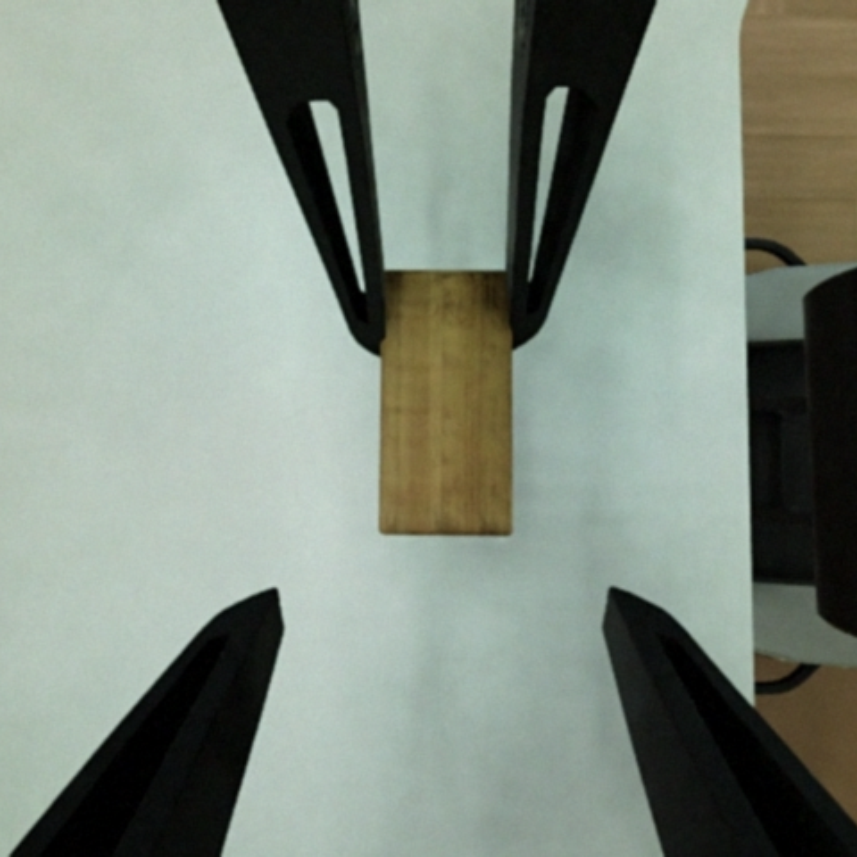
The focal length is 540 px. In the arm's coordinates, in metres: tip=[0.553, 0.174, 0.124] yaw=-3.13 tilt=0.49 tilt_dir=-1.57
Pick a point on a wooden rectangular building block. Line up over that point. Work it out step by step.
Wooden rectangular building block: pixel (465, 474)
Going straight down, the gripper lands at: (441, 527)
Error right in the image ≈ 0.005 m
Error up in the image ≈ 0.022 m
Image right, in the arm's axes = (cos(yaw), sin(yaw)) = (cos(-3.13), sin(-3.13)) = (-1.000, -0.012)
Image up, in the arm's axes = (-sin(yaw), cos(yaw)) = (0.012, -1.000)
Move = error right × image right + error up × image up = 0.005 × (-1.000, -0.012) + 0.022 × (0.012, -1.000) = (-0.005, -0.022) m
New position = tip + move = (0.553, 0.174) + (-0.005, -0.022) = (0.548, 0.152) m
Length of the move = √((-0.005)² + (-0.022)²) = 0.023 m
Lined up before the move (within 0.02 m)? 0.023 ≥ 0.02, so no
